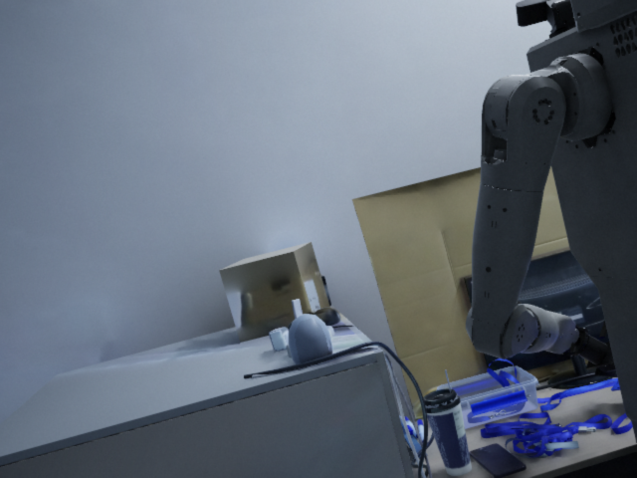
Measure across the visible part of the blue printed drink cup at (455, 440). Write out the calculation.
Physical span ≈ 6.9 cm
Endpoints: (438, 446), (466, 437)
Apparent span = √((466 - 438)² + (446 - 437)²) = 29 px
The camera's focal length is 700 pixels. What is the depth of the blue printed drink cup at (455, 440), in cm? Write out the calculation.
Depth = focal length · physical span / apparent span = 700 · 6.9 / 29 = 166.6 cm
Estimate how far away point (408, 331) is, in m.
2.02
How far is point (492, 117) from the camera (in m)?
1.25
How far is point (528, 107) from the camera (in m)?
1.19
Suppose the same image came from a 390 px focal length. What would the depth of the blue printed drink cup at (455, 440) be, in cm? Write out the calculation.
Depth = focal length · physical span / apparent span = 390 · 6.9 / 29 = 92.8 cm
